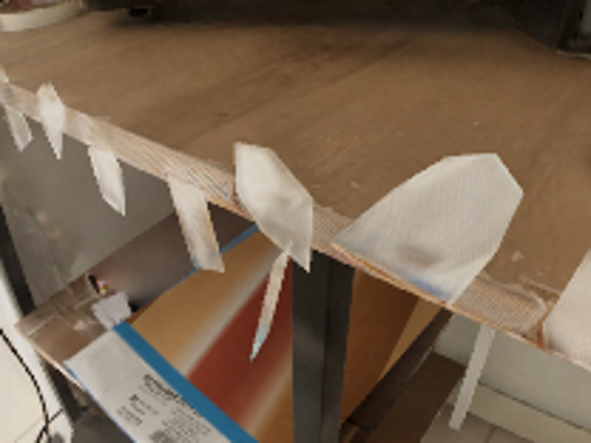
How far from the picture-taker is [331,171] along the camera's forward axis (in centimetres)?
17.9

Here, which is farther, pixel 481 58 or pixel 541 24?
pixel 541 24

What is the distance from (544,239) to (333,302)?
10.0 cm

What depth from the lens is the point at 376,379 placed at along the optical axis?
46.2 cm

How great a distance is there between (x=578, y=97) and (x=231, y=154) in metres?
0.175

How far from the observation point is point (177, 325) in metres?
0.517

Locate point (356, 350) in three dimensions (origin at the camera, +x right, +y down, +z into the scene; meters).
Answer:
(0.054, 0.117, 0.486)

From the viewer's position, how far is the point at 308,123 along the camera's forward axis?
0.208 meters

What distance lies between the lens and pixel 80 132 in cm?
22.8

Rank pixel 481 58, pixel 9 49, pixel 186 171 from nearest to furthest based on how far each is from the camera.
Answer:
pixel 186 171
pixel 481 58
pixel 9 49

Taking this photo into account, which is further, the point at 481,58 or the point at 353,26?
the point at 353,26

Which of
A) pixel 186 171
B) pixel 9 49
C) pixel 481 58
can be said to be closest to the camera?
pixel 186 171

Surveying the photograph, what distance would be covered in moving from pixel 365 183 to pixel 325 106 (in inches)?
2.35

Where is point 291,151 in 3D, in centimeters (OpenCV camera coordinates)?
(-0.2, -2.4, 19.0)

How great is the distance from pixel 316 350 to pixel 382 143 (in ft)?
0.330

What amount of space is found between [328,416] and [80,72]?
0.219 metres

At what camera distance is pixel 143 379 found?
0.466 meters

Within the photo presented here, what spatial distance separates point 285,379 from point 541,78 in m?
0.323

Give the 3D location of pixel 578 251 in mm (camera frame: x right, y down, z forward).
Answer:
(82, 8, 145)

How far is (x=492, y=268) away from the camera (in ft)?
0.459

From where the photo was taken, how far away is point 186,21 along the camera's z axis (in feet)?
1.084

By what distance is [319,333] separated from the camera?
0.235m

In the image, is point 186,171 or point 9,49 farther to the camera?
point 9,49
